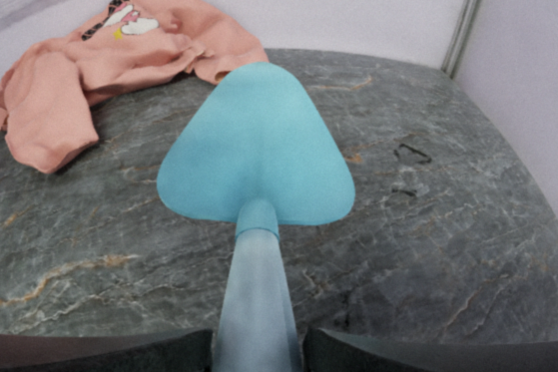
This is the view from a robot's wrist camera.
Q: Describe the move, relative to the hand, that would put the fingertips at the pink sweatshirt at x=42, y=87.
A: left by 313 mm, then up by 206 mm, then forward by 218 mm
